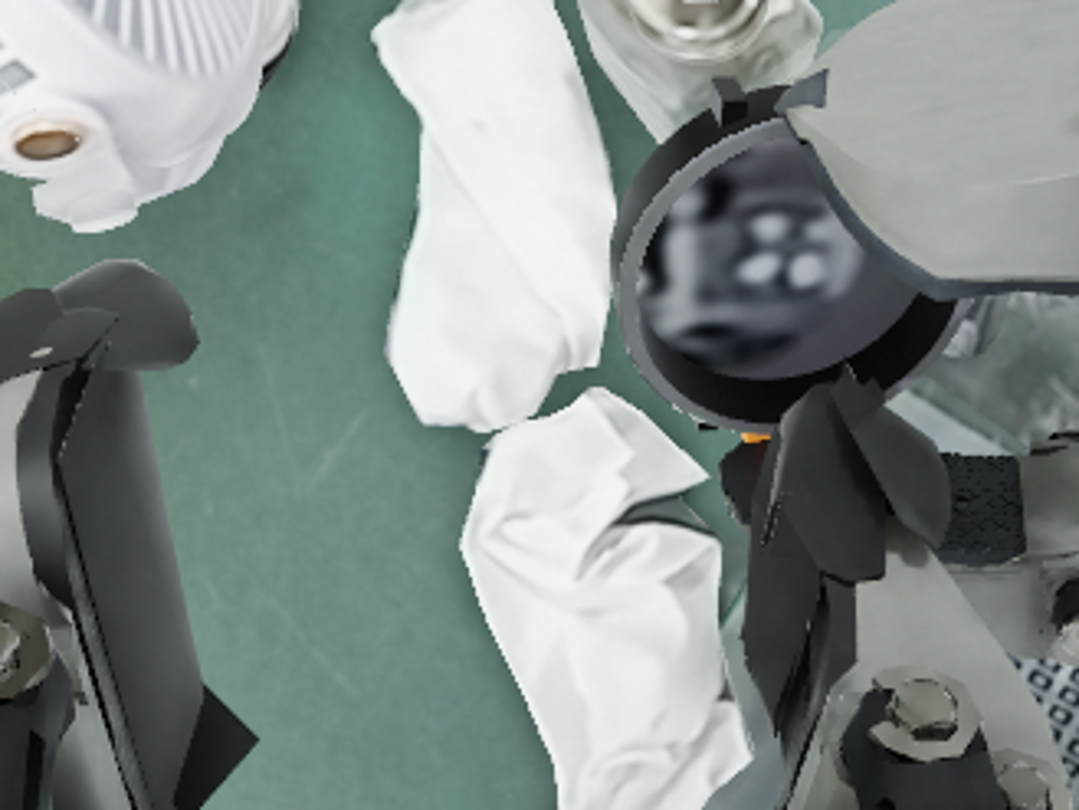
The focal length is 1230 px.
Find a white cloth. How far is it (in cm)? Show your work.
Pixel: (621, 585)
Opposite edges: (524, 699), (717, 632)
Size in the image = sqrt((717 - 524)**2 + (699 - 632)**2) = 204 px
Real size ~ 6.0 cm
Distance from the camera = focal length * real size / size in the image = 1230 * 6.0 / 204 = 36.2 cm
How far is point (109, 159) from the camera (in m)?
0.255
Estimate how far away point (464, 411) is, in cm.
36.1
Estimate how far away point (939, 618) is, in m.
0.096
